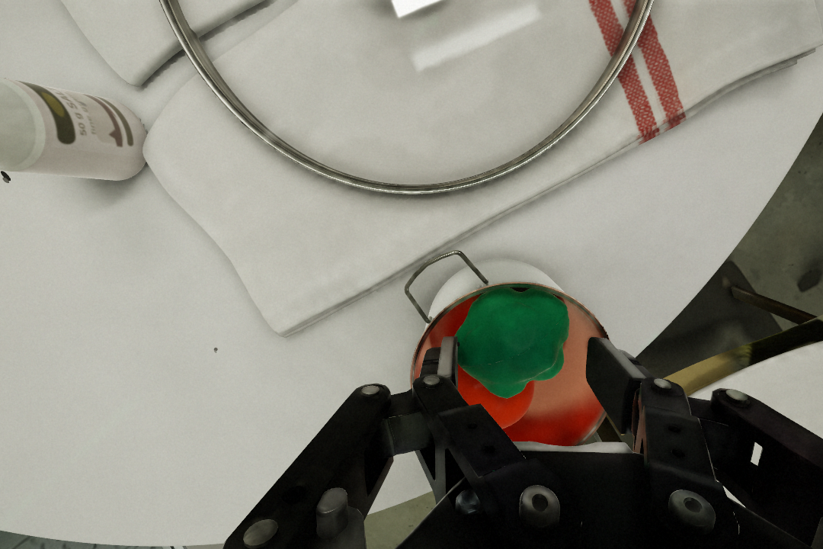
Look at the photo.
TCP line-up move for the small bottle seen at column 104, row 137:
0.20 m to the left / 0.10 m up
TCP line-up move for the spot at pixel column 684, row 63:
0.09 m to the right / 0.13 m up
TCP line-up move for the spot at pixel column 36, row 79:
0.26 m to the left / 0.13 m up
